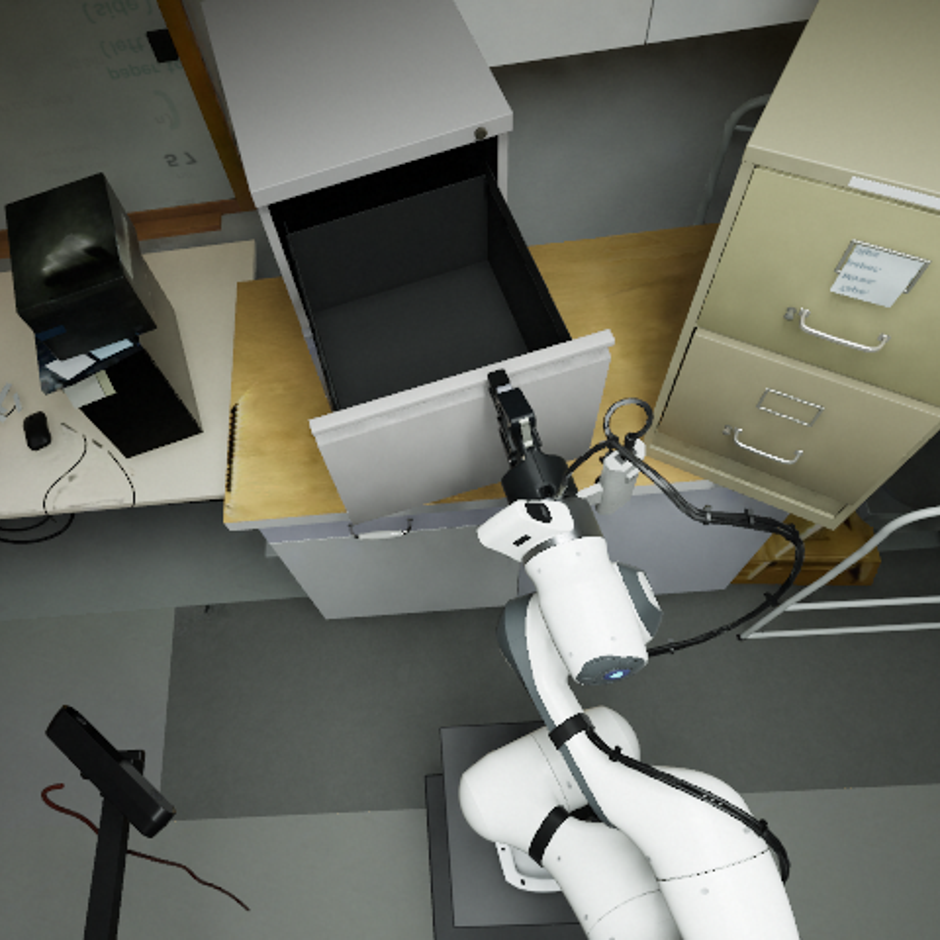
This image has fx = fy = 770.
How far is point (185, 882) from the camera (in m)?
2.158
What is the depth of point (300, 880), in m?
2.121
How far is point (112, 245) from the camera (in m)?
1.461
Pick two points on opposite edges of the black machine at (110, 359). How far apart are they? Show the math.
Actual size ≈ 62.8 cm
Opposite edges: (55, 188), (141, 453)
Size in the image = sqrt((141 - 55)^2 + (453 - 188)^2) = 279 px
